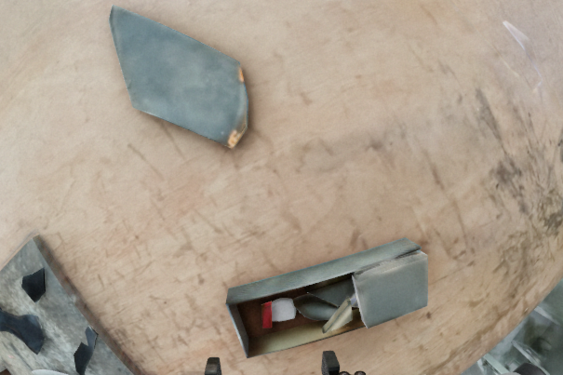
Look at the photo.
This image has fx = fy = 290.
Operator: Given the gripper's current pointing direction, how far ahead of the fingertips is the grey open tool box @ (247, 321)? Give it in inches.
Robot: 3.2
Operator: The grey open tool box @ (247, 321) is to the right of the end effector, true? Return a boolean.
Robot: false
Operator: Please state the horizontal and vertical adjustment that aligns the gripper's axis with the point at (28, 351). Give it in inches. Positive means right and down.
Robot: -11.7, 3.1
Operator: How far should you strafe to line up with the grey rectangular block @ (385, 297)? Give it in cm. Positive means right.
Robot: 9.7
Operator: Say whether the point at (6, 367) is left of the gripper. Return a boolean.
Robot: true
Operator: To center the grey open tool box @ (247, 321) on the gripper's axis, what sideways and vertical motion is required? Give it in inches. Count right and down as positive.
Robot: -0.7, 0.5
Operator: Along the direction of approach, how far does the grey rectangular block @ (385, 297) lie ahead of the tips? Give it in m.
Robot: 0.045
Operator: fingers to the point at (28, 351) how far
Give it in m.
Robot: 0.314
